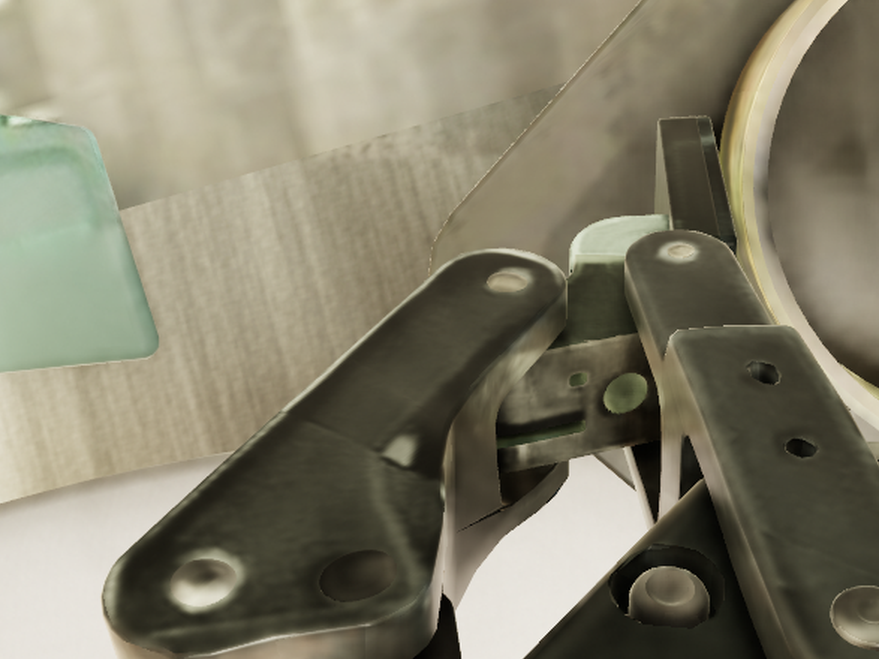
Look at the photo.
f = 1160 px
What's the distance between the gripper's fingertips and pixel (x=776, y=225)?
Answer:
21 mm
